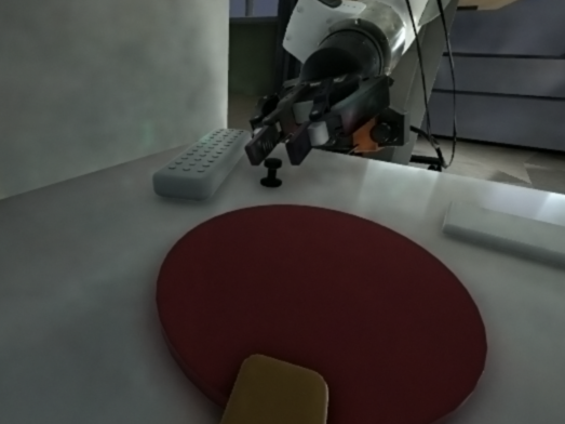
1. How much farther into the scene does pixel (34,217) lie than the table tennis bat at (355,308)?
5.2 cm
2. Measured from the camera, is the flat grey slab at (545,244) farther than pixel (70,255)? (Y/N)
Y
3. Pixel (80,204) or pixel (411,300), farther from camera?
pixel (80,204)
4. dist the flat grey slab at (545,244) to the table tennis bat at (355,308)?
14.8 cm
